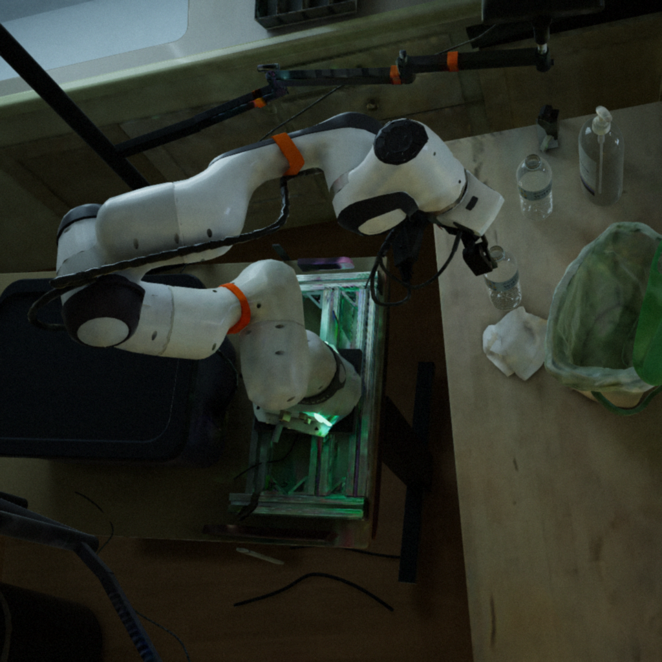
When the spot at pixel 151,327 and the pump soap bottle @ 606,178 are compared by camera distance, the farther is the pump soap bottle @ 606,178.
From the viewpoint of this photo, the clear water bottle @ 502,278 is 153 cm away.
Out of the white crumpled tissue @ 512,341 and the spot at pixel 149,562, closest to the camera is the white crumpled tissue @ 512,341.
